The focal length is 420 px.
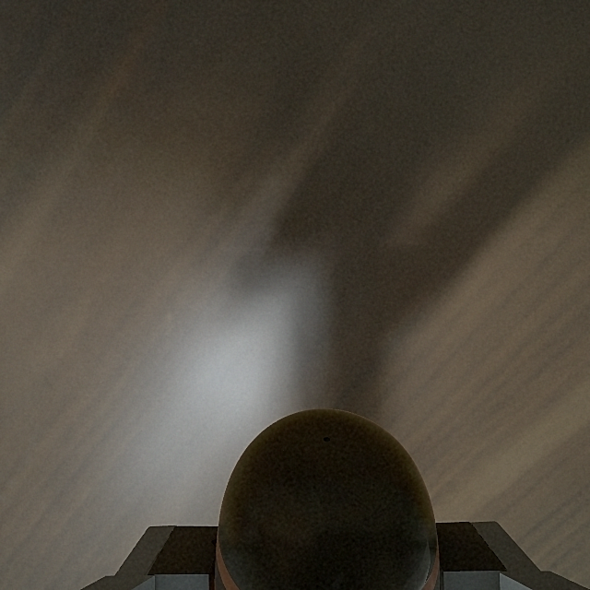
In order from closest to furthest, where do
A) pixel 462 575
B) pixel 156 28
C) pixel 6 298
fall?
pixel 462 575, pixel 156 28, pixel 6 298

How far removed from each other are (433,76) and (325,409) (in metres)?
0.088

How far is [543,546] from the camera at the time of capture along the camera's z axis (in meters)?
0.163

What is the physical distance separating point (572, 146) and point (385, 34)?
0.057 metres

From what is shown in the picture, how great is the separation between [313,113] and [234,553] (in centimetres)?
9.8

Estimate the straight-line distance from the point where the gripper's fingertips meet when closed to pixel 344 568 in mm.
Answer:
38

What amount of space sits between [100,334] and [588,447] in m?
0.167

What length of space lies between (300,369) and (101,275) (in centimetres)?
6.7

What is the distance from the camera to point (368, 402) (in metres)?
0.140

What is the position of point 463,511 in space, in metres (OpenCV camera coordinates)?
(0.062, 0.080, 0.157)

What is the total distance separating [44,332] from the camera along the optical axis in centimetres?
13.2

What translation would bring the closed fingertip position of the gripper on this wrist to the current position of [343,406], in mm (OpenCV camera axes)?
(11, -14, 58)

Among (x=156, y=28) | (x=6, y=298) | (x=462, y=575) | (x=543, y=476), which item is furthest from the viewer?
(x=543, y=476)

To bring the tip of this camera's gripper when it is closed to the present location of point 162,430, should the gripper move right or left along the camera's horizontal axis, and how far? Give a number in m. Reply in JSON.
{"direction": "left", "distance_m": 0.050}

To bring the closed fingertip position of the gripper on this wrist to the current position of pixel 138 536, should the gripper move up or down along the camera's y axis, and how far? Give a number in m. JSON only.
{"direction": "down", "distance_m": 0.041}

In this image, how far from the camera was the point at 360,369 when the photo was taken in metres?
0.136

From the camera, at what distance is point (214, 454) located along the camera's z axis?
148mm

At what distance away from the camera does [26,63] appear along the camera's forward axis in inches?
4.16

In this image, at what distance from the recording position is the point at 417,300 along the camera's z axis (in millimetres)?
127

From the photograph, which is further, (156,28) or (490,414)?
(490,414)

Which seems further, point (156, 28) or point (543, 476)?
point (543, 476)

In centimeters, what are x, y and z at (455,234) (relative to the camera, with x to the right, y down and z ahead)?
(4.6, -1.7, 12.0)

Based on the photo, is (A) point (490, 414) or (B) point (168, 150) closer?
(B) point (168, 150)

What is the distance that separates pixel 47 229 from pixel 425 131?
0.107m

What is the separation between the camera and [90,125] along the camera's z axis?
11.1 cm

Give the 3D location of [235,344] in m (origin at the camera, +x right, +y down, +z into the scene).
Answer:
(-0.019, 0.015, 0.133)

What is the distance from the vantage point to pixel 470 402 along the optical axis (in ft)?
0.459
